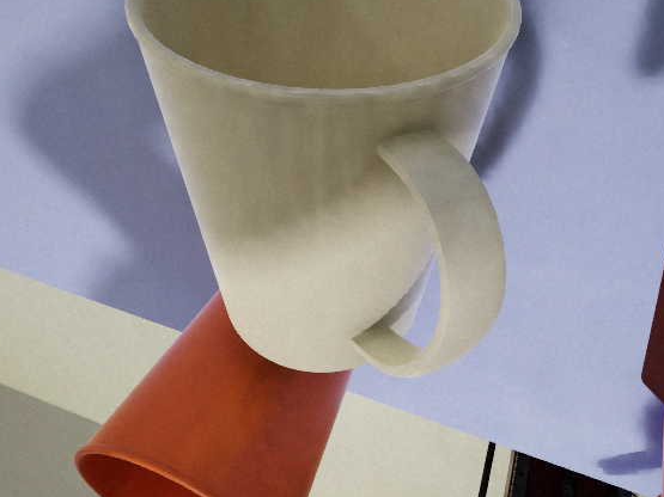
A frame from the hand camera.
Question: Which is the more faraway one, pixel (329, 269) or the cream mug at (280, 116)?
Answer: pixel (329, 269)

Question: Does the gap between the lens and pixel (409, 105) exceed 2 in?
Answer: yes

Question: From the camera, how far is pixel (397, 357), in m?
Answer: 0.13 m

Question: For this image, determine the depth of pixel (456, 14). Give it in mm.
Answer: 137 mm

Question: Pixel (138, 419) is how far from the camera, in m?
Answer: 0.18 m

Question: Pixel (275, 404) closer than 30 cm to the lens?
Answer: yes

